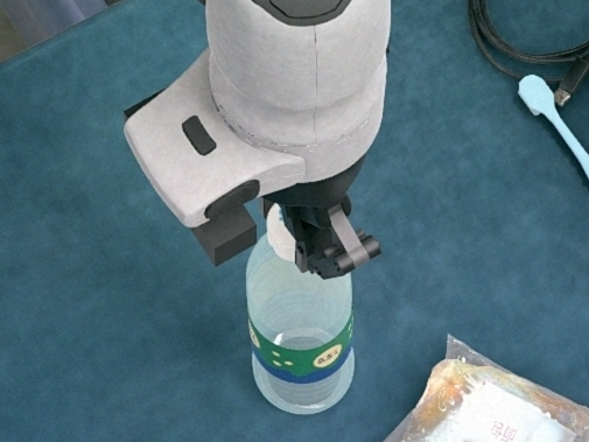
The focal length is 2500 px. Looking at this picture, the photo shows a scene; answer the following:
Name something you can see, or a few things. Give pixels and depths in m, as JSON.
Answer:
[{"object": "toothbrush", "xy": [545, 104], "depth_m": 1.691}]

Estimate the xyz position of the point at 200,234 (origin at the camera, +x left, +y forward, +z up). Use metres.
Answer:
(0.048, 1.271, -0.007)

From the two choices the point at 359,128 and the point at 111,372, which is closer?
the point at 359,128

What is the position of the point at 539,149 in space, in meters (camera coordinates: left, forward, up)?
(-0.166, 1.694, 0.048)

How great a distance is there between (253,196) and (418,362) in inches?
15.98

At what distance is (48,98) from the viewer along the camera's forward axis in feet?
5.600

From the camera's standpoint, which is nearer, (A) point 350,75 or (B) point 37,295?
(A) point 350,75

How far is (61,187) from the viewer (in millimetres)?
1681

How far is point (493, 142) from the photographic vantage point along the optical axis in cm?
169.6

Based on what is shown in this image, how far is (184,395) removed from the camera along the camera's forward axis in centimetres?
162.4

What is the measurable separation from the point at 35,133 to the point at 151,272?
0.130m

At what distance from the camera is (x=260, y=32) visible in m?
1.130

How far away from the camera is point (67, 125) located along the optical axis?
66.90 inches

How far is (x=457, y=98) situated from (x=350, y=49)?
0.567 meters

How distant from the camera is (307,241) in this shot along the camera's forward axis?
1.380m

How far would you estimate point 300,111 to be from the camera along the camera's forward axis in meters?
1.191

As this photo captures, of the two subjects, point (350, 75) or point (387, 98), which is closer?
point (350, 75)

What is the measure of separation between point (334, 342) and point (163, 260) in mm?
182
